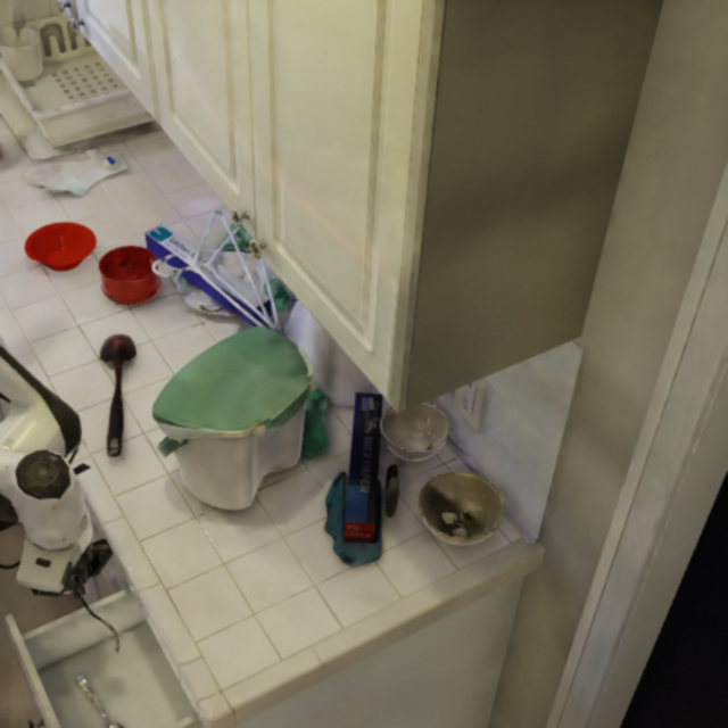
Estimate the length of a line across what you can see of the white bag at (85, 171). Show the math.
Real size ≈ 20.6 cm
Edges: (41, 185), (123, 160)
Size in the image = √((123 - 41)² + (185 - 160)²) = 86 px
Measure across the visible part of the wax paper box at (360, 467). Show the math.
Real size ≈ 5.1 cm
Edges: (349, 466), (378, 469)
Size in the image = √((378 - 349)² + (469 - 466)²) = 29 px
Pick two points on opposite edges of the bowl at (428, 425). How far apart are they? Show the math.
Real size ≈ 12.7 cm
Edges: (382, 436), (450, 427)
Size in the image = √((450 - 382)² + (436 - 427)²) = 69 px
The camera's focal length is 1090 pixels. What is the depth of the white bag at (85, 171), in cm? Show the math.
Depth = focal length × real size / size in the image = 1090 × 20.6 / 86 = 261.1 cm
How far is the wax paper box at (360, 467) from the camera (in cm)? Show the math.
Depth = focal length × real size / size in the image = 1090 × 5.1 / 29 = 191.7 cm
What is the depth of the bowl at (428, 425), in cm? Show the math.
Depth = focal length × real size / size in the image = 1090 × 12.7 / 69 = 200.6 cm
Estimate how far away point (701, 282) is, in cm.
126.9
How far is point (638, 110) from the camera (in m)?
1.294
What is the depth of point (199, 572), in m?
1.805
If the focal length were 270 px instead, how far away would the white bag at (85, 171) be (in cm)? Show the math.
Depth = focal length × real size / size in the image = 270 × 20.6 / 86 = 64.7 cm
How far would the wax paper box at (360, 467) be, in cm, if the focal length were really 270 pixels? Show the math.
Depth = focal length × real size / size in the image = 270 × 5.1 / 29 = 47.5 cm
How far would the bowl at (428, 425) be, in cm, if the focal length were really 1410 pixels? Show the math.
Depth = focal length × real size / size in the image = 1410 × 12.7 / 69 = 259.5 cm
